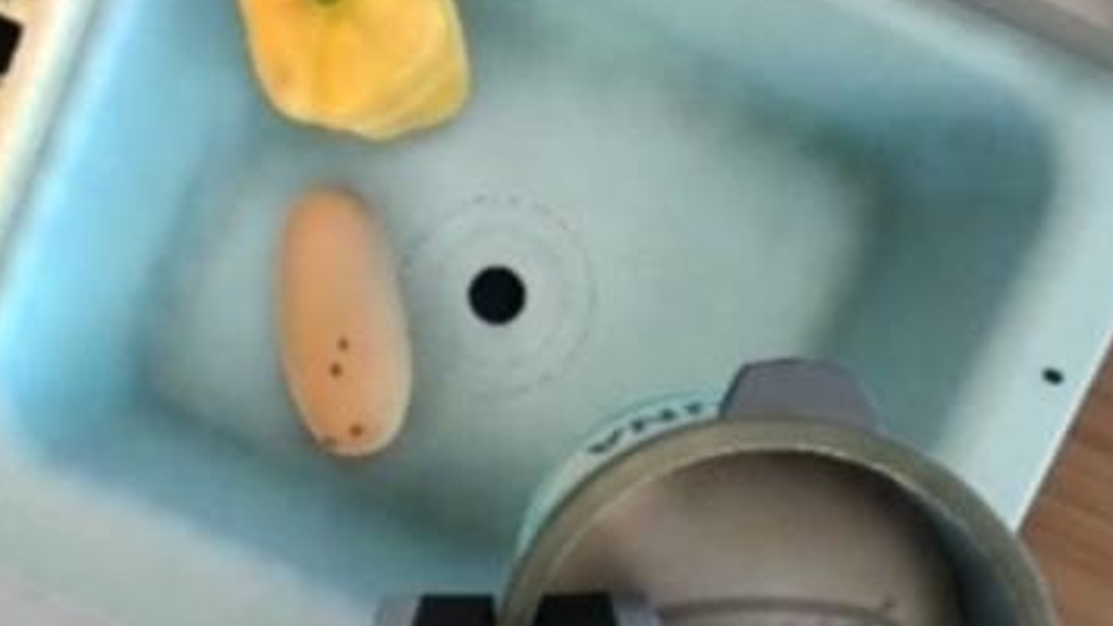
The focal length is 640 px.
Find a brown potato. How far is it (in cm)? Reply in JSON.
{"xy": [331, 366], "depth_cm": 16.8}
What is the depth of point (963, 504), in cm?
7.2
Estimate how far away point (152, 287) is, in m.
0.193
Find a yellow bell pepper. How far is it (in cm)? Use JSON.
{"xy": [359, 64], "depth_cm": 14.1}
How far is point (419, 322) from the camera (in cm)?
19.9
